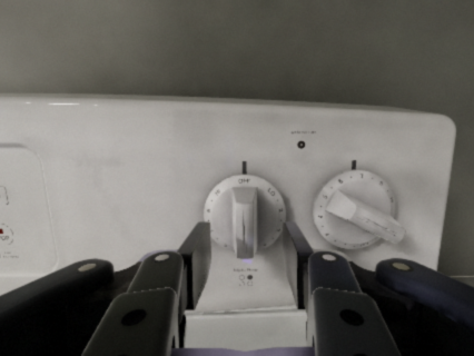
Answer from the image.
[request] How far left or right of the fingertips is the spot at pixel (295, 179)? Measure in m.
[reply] 0.032 m to the right
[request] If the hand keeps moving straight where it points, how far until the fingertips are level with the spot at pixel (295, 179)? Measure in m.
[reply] approx. 0.034 m
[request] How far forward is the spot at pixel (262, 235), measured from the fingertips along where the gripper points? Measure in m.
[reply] approx. 0.025 m
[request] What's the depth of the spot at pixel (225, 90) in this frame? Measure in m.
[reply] approx. 0.230 m
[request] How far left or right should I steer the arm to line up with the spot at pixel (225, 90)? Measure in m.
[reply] 0.024 m to the left
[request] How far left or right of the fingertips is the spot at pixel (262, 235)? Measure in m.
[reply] 0.009 m to the right
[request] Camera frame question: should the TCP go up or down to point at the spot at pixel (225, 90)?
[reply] up
